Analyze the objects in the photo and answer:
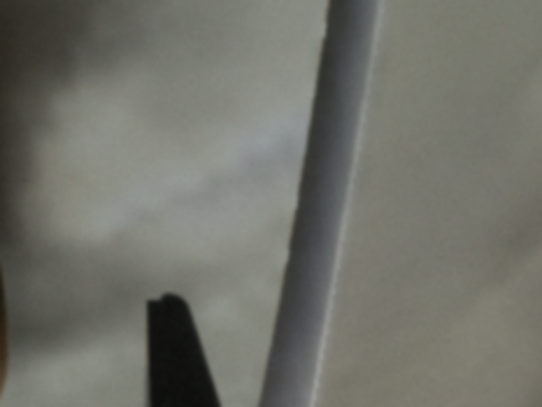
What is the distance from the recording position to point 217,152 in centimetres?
10.1

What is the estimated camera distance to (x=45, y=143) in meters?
0.091

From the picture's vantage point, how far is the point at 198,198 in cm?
10.4

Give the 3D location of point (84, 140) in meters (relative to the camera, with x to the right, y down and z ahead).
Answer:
(-0.016, -0.005, 0.093)

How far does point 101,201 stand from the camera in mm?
99

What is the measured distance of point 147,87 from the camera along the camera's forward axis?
9.2 cm

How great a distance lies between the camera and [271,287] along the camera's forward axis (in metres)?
0.118

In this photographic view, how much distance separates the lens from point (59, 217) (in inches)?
3.85

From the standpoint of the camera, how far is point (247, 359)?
4.94 inches

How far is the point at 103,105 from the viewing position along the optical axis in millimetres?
92

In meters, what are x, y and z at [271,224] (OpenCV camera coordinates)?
(0.000, 0.002, 0.111)
